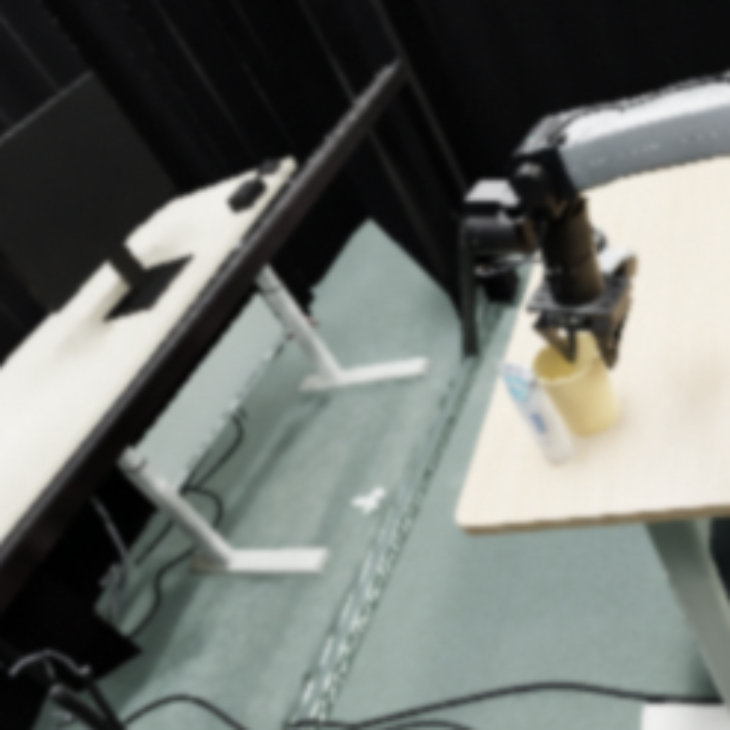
Does the camera see the white toothpaste tube at (536, 418) at a greater distance than pixel (134, 273)? no
What depth does the camera see pixel (704, 305) at in m? Roughly is fine. 1.0 metres
Please identify which of pixel (57, 190) and pixel (202, 311) is nearest the camera. pixel (202, 311)
